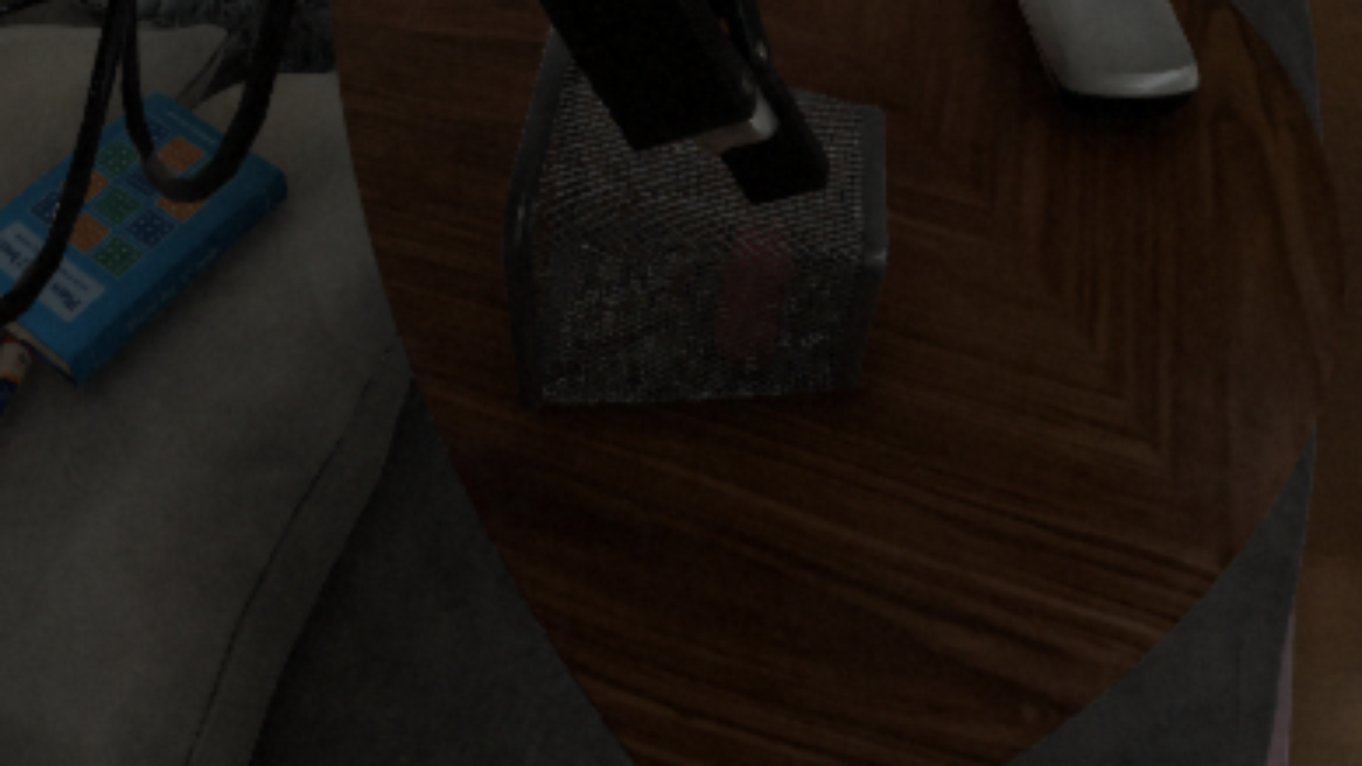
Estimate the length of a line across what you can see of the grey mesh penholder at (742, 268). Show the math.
Actual span: about 11.2 cm
Endpoints: (504, 211), (875, 301)
Span in the image = sqrt((875 - 504)^2 + (301 - 211)^2) = 382 px
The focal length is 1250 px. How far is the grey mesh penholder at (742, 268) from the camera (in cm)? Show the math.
Distance = focal length * actual span / span in the image = 1250 * 11.2 / 382 = 36.6 cm
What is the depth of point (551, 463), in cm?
39.2
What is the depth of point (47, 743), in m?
0.620
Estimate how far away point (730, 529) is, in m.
0.375
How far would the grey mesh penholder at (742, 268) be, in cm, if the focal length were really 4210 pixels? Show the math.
Distance = focal length * actual span / span in the image = 4210 * 11.2 / 382 = 123.4 cm
